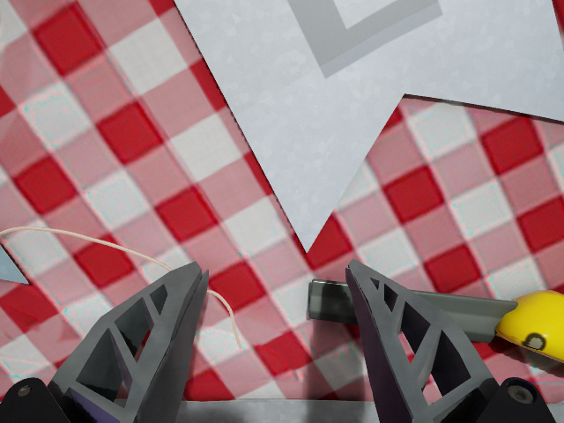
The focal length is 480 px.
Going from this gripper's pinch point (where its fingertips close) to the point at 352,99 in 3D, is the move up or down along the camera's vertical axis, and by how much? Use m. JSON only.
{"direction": "up", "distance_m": 0.061}

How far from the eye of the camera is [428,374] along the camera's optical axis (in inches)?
4.92

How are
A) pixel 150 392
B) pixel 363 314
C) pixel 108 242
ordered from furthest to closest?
pixel 108 242
pixel 363 314
pixel 150 392

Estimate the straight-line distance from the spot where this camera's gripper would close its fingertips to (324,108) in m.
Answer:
0.06

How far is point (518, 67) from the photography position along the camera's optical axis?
167 mm

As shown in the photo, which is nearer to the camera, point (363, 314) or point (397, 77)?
point (363, 314)

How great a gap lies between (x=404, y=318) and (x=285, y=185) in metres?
0.07

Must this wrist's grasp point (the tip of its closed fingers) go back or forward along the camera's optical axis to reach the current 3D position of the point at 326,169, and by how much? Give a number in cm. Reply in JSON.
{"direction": "forward", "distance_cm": 2.0}

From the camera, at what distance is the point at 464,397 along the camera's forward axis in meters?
0.10

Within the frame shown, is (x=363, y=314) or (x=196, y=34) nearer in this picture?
(x=363, y=314)

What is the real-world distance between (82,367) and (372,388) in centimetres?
7.2

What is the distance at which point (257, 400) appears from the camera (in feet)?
0.69

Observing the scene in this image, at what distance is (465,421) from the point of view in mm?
111

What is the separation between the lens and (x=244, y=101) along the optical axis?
0.17 m

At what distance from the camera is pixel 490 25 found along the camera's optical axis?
16.3cm

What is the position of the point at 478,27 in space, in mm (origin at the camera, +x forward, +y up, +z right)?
(163, 63, 67)

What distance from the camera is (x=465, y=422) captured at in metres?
0.11

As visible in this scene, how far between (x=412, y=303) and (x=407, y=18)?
97 mm

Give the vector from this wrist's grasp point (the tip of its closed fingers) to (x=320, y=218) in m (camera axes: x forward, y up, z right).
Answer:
(0.026, 0.018, 0.017)

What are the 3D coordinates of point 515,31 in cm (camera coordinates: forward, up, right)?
(16.3, 6.2, 8.0)

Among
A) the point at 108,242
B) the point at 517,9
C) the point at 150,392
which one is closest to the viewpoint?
the point at 150,392

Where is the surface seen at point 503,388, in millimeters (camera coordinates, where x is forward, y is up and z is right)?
(96, -36, 45)

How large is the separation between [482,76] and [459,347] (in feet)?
0.33

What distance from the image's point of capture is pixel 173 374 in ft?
0.39

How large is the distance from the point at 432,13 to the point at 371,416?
0.17 metres

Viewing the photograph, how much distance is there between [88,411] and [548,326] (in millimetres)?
161
